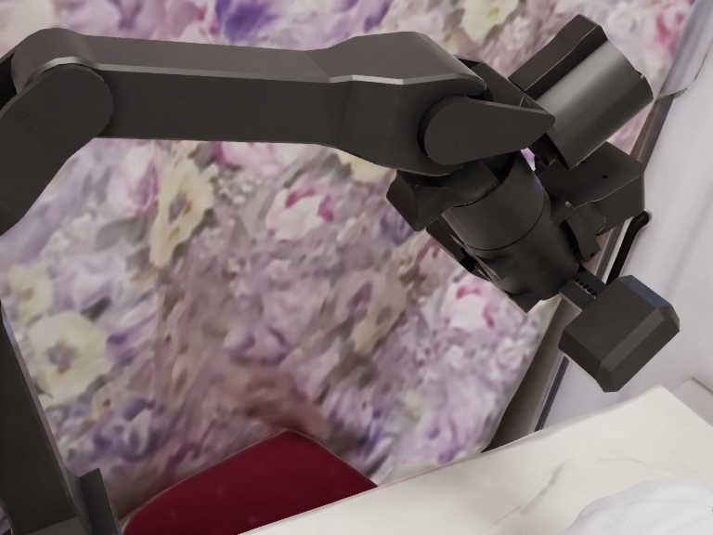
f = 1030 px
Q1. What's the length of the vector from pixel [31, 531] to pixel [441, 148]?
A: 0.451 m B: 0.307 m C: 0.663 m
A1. B

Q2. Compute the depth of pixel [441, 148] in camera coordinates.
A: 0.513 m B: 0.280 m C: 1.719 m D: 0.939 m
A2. A

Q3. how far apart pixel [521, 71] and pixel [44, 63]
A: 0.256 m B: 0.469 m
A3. A

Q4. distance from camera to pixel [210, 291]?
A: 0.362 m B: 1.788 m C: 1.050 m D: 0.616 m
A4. C

